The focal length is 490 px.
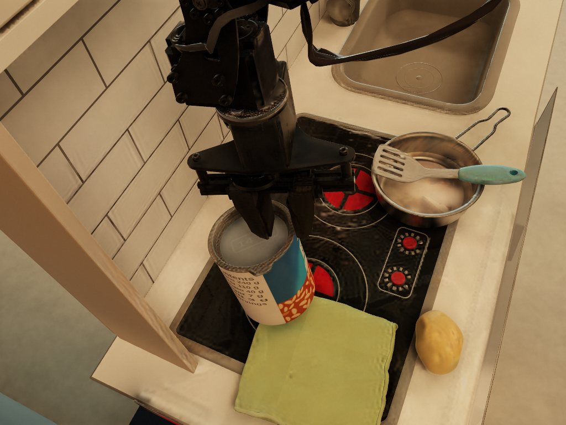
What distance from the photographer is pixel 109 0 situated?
0.287 metres

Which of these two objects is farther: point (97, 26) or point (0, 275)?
point (0, 275)

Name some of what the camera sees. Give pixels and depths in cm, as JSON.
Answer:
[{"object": "yellow potato", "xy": [441, 334], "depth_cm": 35.5}, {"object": "grey spatula", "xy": [482, 177], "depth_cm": 41.4}]

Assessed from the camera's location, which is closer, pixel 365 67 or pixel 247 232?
pixel 247 232

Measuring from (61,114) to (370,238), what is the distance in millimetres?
272

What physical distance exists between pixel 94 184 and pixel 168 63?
10.6cm

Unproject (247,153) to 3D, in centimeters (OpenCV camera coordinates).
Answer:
(-2.0, -3.3, 27.6)

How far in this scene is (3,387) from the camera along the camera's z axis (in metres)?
1.091

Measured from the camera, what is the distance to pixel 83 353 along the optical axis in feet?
3.669

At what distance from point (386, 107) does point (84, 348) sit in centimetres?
93.1

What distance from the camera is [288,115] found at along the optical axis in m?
0.282

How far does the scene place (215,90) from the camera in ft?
0.771

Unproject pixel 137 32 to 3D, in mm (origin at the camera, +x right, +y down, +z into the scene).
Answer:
(-95, -118, 318)

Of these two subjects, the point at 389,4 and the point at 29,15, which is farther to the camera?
the point at 389,4

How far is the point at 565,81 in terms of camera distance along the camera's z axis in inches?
57.47

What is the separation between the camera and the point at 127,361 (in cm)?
39.9

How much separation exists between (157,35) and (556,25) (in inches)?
19.39

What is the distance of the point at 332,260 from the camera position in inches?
16.89
